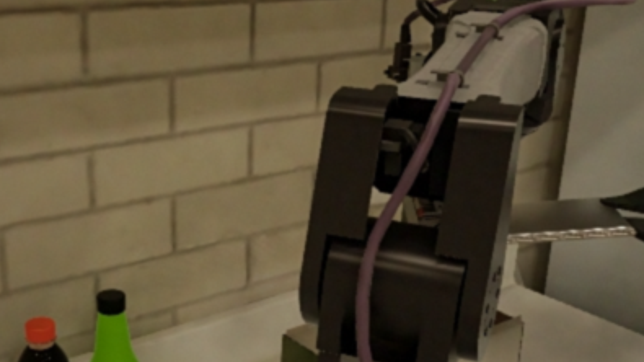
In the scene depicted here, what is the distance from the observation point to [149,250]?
952mm

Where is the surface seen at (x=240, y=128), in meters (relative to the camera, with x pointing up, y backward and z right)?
(0.062, -0.997, -0.096)

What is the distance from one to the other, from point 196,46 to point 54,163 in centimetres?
20.4

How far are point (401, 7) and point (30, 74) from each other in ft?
1.68

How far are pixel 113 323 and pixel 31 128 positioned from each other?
0.700 feet

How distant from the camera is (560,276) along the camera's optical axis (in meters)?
1.44

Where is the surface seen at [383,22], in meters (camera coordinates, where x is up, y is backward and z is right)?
(0.201, -1.111, 0.077)

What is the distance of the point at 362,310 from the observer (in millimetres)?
410

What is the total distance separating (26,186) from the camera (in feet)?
2.73

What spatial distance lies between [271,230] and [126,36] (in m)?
0.32

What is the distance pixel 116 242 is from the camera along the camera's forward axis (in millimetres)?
920

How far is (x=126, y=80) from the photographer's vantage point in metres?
0.88

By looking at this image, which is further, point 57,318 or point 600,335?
point 600,335

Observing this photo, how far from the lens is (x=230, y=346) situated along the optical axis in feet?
3.44

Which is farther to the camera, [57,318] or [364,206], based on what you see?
[57,318]

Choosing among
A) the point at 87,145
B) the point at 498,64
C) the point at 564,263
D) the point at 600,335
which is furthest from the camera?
the point at 564,263

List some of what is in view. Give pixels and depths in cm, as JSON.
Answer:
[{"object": "silver metallic box", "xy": [556, 227], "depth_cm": 106.4}]

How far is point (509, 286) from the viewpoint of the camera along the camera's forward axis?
4.675 feet
